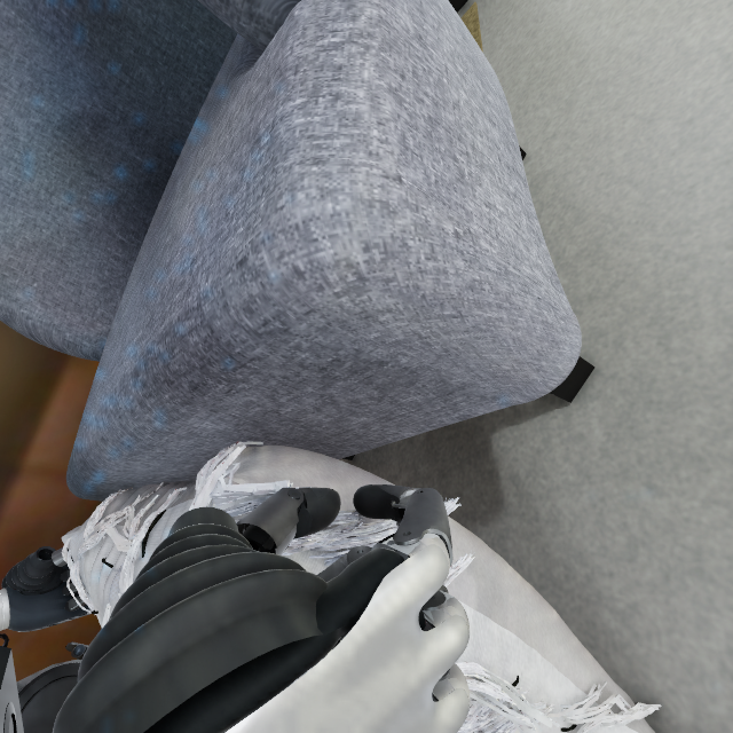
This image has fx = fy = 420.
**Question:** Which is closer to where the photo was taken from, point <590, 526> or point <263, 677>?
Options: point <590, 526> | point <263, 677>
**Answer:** point <263, 677>

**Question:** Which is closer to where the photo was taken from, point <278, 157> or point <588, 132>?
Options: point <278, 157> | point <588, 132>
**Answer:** point <278, 157>

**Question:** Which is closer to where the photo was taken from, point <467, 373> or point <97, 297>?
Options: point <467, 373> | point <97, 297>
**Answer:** point <467, 373>

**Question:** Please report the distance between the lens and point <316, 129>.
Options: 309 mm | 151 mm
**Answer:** 151 mm

